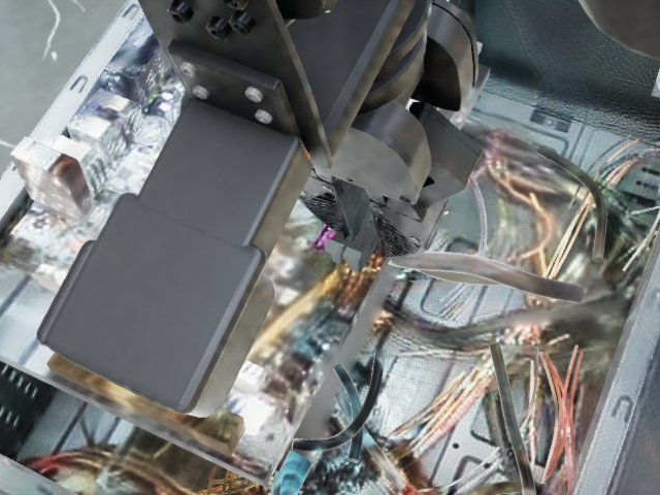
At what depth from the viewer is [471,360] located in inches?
22.87

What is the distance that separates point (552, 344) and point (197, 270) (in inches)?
15.97

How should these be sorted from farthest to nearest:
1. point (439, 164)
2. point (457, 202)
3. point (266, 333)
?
point (457, 202) → point (266, 333) → point (439, 164)

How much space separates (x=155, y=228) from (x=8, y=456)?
40.8cm

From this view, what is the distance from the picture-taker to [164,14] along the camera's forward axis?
20.3cm

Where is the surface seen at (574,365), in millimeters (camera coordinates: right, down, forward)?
(158, 76, 573)

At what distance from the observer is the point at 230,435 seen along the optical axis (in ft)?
1.228

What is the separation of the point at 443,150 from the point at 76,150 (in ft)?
0.712

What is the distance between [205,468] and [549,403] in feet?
0.724

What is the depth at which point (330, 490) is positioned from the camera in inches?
21.71

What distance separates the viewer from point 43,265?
0.420 m

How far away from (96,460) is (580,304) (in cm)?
33.1

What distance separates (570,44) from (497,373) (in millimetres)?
237

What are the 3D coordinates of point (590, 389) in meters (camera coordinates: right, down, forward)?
(0.165, 0.090, 0.565)

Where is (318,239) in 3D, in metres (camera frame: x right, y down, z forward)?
(-0.006, -0.004, 0.443)

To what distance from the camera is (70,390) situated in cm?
40.4

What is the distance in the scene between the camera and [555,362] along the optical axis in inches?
22.64

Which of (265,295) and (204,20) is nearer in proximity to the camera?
(204,20)

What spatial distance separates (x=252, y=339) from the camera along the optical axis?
23.7cm

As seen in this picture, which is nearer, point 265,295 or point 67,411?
point 265,295

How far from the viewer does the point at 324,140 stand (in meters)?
0.231

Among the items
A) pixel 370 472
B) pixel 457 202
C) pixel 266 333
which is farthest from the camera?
pixel 457 202

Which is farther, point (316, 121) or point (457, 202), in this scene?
point (457, 202)
